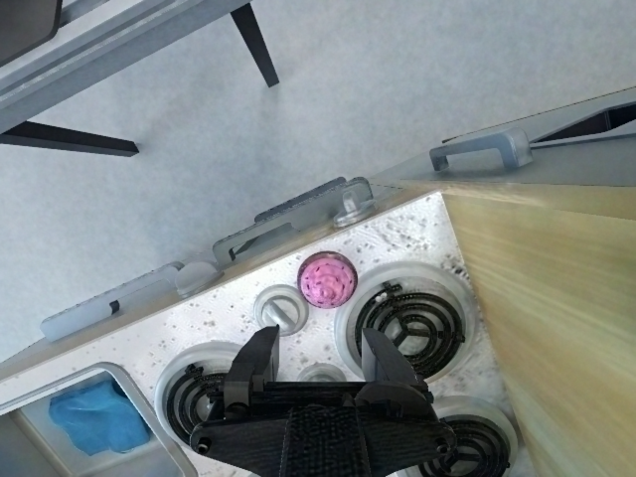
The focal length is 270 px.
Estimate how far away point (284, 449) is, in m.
0.091
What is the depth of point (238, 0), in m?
0.166
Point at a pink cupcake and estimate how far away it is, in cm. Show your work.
Location: (317, 281)
Edge pixels: (306, 258), (347, 300)
Size in pixels = √((347 − 306)² + (300 − 258)²) = 59 px
Actual size ≈ 4.9 cm
Depth = focal length × actual size / size in pixels = 270 × 4.9 / 59 = 22.4 cm
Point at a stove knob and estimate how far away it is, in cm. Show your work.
Location: (278, 306)
Edge pixels: (264, 304), (297, 321)
Size in pixels = √((297 − 264)² + (321 − 304)²) = 37 px
Actual size ≈ 3.6 cm
Depth = focal length × actual size / size in pixels = 270 × 3.6 / 37 = 26.3 cm
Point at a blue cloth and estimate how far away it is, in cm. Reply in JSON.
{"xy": [109, 422], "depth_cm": 37.1}
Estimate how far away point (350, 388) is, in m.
0.127
